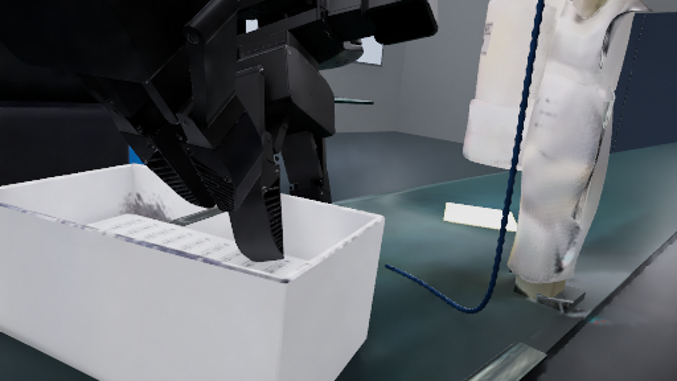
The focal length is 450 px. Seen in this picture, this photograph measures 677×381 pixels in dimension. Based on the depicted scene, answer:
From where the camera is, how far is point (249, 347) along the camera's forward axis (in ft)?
0.642

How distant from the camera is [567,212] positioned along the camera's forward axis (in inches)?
13.96

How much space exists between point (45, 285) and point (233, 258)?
10.4cm

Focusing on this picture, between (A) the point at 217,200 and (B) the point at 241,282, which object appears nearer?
(B) the point at 241,282

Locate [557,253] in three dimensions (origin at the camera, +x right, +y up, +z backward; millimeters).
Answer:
(177, -51, -365)

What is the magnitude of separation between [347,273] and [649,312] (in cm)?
32.4

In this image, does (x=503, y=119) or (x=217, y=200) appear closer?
(x=217, y=200)

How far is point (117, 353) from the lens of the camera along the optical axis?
0.769ft

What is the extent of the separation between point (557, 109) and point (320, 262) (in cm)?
25.1

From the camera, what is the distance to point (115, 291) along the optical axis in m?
0.224

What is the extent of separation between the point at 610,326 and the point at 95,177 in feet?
1.401

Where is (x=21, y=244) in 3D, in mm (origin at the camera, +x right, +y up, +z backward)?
(-175, -30, -250)

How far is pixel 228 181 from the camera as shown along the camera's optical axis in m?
0.218

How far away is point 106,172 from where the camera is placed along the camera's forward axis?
1.145 feet

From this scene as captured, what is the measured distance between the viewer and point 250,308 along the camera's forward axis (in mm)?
191

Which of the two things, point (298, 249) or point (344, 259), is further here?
point (298, 249)

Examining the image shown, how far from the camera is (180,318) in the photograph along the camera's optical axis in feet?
0.686
